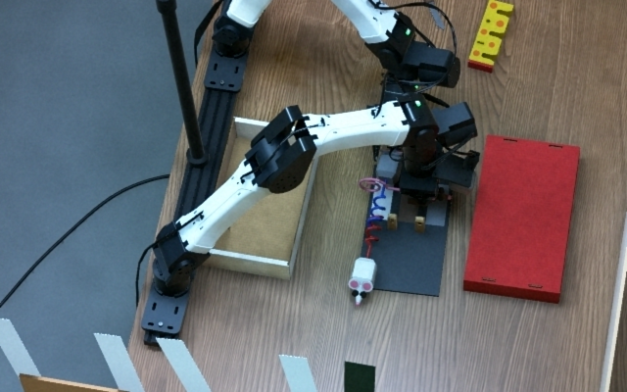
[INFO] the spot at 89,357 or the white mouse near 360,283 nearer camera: white mouse near 360,283
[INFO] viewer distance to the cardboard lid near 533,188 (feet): 14.0
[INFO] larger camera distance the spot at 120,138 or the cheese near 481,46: spot at 120,138
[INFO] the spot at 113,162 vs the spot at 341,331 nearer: spot at 341,331
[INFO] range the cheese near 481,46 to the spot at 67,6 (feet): 4.3
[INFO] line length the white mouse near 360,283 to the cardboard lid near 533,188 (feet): 1.2
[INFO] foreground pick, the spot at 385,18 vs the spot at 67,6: spot at 385,18
